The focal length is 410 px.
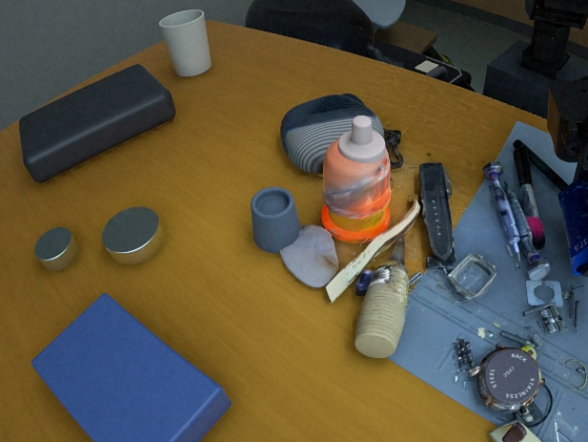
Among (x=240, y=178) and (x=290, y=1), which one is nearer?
(x=240, y=178)

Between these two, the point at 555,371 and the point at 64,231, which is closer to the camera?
the point at 555,371

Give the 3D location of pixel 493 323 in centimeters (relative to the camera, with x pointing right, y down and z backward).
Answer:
(14.6, 7.7, -27.6)

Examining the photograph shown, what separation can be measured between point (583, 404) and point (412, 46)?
1.457 m

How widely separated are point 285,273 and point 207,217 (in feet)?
0.322

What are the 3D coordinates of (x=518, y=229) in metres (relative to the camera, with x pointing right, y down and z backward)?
(0.192, 0.012, -0.318)

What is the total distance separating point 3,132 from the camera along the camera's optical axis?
531 mm

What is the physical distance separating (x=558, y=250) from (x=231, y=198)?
0.304 meters

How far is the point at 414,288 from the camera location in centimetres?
30.4

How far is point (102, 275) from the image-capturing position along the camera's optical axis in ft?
1.099

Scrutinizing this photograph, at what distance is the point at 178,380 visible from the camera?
9.18 inches

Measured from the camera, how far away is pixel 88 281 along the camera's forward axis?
331mm

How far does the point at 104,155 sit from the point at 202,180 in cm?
14.8

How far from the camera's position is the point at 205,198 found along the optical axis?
1.284ft

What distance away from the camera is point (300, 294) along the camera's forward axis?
31.2 centimetres

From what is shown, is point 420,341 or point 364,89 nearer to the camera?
point 420,341

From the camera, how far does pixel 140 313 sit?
12.11 inches

